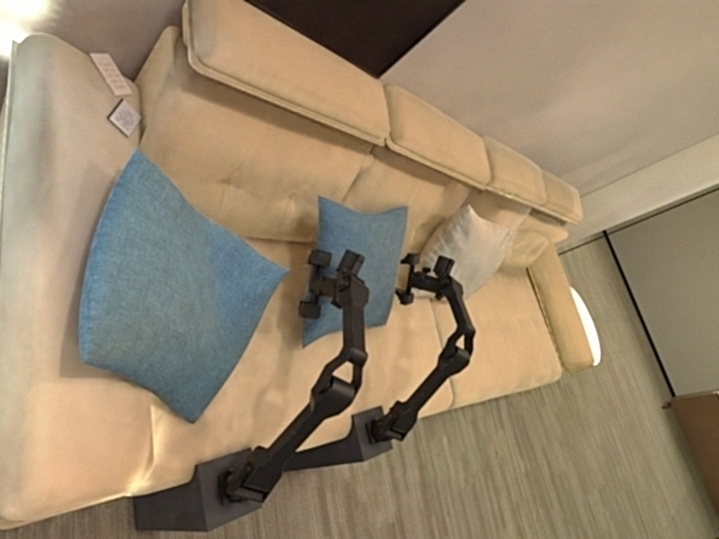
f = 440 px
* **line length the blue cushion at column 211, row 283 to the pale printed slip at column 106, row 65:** 1.9 feet.
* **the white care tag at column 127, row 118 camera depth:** 3.3 feet.
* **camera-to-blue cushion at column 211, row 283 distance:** 3.0 feet.
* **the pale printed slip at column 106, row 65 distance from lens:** 3.3 feet.
